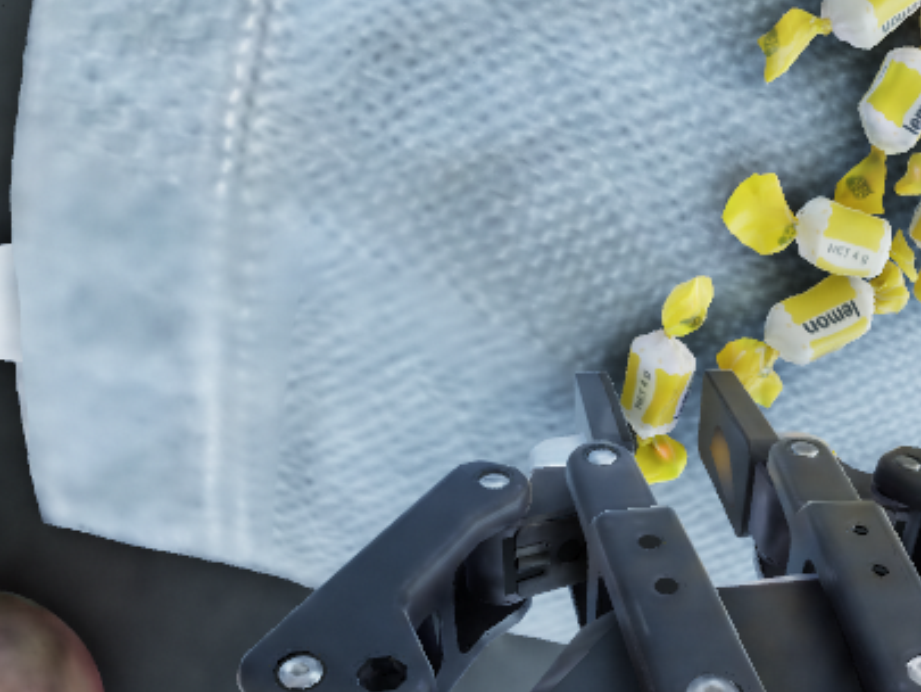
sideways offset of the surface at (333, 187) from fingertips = Left 7.2 cm.
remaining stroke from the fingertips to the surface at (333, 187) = 0.8 cm.
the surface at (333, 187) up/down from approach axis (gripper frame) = Up 5.0 cm.
